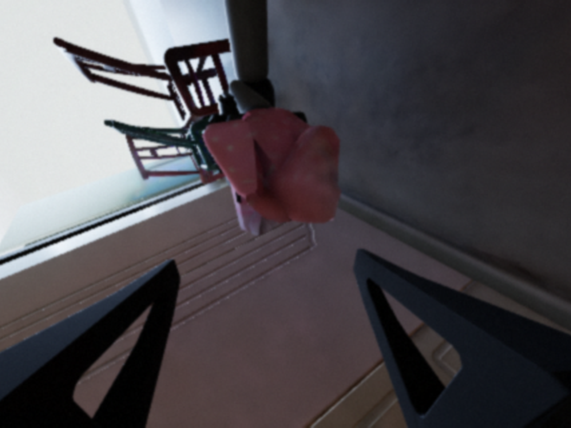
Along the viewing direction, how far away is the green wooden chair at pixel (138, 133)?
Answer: 1077mm
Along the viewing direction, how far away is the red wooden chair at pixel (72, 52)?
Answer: 807mm
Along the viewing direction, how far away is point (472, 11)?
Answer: 362mm
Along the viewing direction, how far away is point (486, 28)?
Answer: 358mm
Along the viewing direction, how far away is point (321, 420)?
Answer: 296mm
